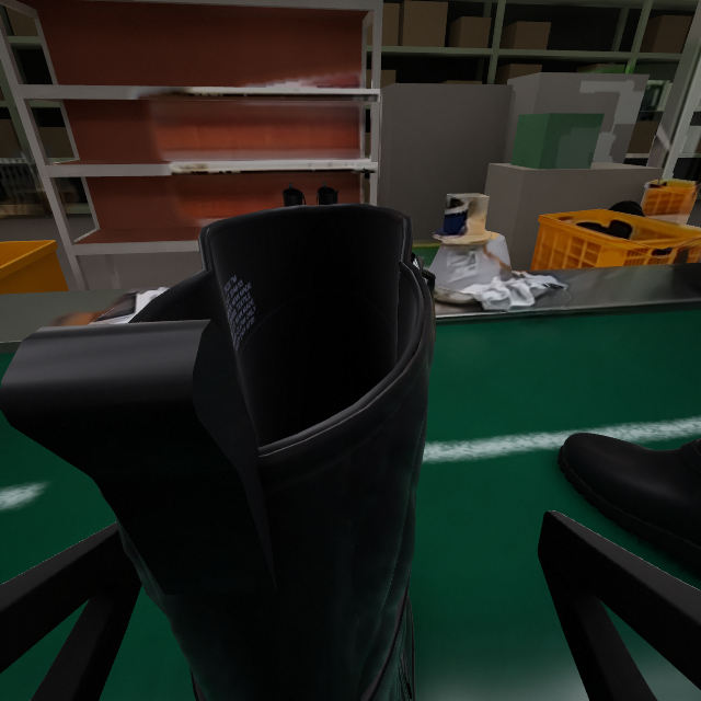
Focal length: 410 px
Report the depth value at the black boot at x=250, y=438. [millimetres]
33 millimetres
how far the black boot at x=250, y=438 from the spot at x=474, y=412
[millimetres]
574 millimetres
Find which of the spot at x=546, y=505 and the white rag at x=523, y=289 lies farther from the camera.
the white rag at x=523, y=289
What's the depth to the spot at x=558, y=558? [millimetres]
94 millimetres
Work out how far the spot at x=332, y=393 is from the camera's viewpoint. [millimetres]
199 millimetres
